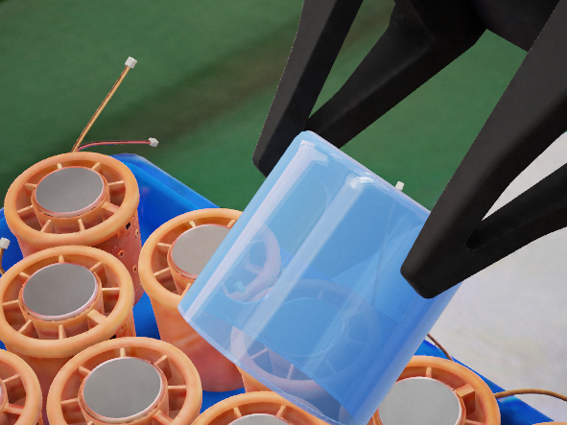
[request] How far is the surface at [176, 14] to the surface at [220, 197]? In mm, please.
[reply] 204mm
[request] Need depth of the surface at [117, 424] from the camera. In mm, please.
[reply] 533mm
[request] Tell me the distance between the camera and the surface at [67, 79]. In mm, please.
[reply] 1018mm
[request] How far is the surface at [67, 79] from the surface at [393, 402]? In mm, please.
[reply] 548mm
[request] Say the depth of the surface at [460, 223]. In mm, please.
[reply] 336mm
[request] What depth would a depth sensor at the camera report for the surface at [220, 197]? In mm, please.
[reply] 915mm
